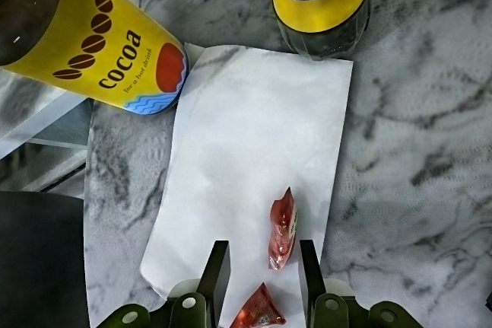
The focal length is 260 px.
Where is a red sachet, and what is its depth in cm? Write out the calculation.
Location: (287, 210)
Opposite edges: (281, 268), (284, 194)
Span in the image = √((284 − 281)² + (268 − 194)²) = 74 px
Physical span ≈ 5.0 cm
Depth = focal length × physical span / span in the image = 260 × 5.0 / 74 = 17.6 cm
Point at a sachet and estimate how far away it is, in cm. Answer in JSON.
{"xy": [259, 305], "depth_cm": 18.1}
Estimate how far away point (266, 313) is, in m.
0.178
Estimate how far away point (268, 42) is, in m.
0.223
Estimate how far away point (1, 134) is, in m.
0.541
